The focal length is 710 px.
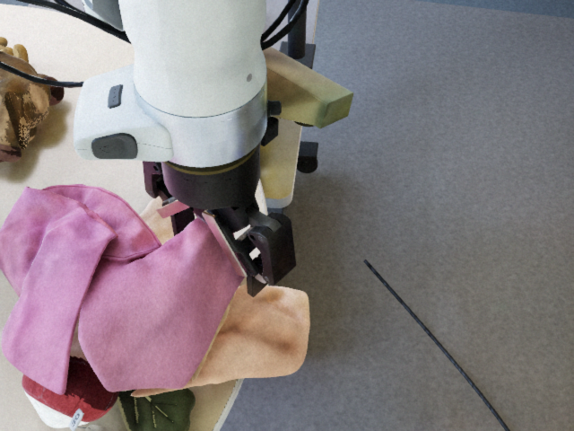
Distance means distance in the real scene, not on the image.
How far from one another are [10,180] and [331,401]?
1.203 m

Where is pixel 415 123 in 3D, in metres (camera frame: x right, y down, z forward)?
(0.451, -0.322, 2.488)

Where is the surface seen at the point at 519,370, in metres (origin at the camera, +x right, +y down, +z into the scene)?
(0.613, 0.407, 1.868)

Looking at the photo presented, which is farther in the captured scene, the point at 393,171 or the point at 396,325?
the point at 393,171

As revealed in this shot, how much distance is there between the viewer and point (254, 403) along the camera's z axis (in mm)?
1803

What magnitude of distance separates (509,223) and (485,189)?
0.484 ft

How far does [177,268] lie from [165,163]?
0.111m

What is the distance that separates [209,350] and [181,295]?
59mm

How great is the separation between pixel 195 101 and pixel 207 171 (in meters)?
0.066

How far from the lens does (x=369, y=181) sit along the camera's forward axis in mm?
2305

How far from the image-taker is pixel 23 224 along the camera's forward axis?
63.6cm

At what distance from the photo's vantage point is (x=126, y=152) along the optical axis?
1.555 feet

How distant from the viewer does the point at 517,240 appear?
215.2 centimetres

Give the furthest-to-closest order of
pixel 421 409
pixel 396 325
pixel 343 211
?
pixel 343 211 > pixel 396 325 > pixel 421 409

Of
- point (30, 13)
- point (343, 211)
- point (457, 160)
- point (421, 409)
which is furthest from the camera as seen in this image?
point (457, 160)

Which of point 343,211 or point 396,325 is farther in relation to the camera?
point 343,211

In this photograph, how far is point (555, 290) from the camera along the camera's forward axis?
2.033 meters

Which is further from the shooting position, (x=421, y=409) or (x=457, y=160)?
(x=457, y=160)

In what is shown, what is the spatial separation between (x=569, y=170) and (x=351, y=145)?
723mm

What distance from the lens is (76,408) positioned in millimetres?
568

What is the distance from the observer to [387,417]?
1782 mm

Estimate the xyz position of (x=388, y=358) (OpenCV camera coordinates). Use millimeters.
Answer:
(271, 381, 1888)

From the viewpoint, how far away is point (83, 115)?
47.6cm
